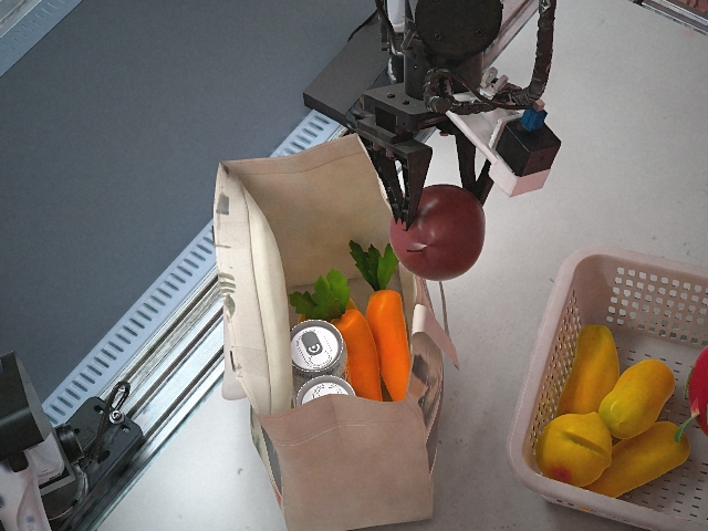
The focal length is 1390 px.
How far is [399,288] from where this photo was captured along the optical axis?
143.7cm

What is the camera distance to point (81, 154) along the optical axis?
5.140 feet

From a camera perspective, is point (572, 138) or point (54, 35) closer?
point (572, 138)

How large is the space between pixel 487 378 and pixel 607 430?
0.16 metres

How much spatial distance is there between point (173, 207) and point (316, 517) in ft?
1.43

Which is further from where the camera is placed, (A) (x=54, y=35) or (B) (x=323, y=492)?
(A) (x=54, y=35)

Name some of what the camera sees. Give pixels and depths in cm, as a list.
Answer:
- yellow rounded fruit (576, 457): 123.1 cm
- yellow elongated food (622, 415): 125.4 cm
- dark red round fruit (450, 215): 102.8 cm

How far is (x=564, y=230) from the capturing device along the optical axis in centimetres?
146.6

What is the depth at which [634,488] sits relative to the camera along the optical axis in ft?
4.29

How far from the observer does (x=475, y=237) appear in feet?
3.39

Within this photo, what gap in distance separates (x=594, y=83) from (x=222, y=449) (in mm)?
592

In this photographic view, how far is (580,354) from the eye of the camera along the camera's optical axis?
1.33 m

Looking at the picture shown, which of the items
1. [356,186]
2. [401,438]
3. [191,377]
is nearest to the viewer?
[401,438]

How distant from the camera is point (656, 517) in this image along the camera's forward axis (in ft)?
3.88

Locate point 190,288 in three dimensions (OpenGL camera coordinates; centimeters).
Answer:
(-17.1, -2.4, -146.1)

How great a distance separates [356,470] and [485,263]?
36.8cm

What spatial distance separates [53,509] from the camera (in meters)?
1.29

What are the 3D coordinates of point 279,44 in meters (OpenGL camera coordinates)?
(-0.088, 0.259, -1.633)
